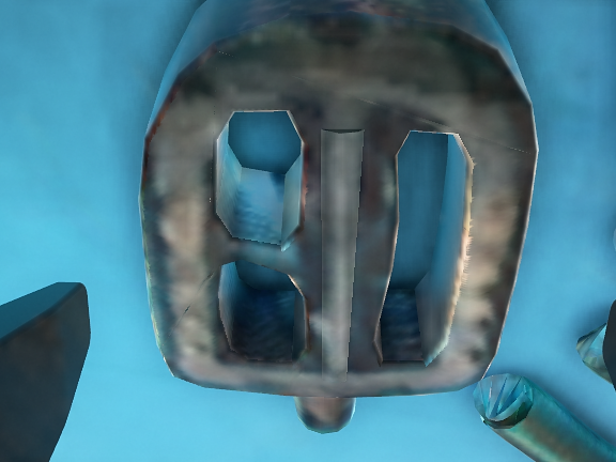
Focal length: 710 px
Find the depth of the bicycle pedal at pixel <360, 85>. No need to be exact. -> Approximately 0.10 m
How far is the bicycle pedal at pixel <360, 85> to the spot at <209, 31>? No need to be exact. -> Approximately 0.02 m
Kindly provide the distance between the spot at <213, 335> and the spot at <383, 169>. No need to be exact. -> Approximately 0.05 m
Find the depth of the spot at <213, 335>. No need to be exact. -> Approximately 0.13 m
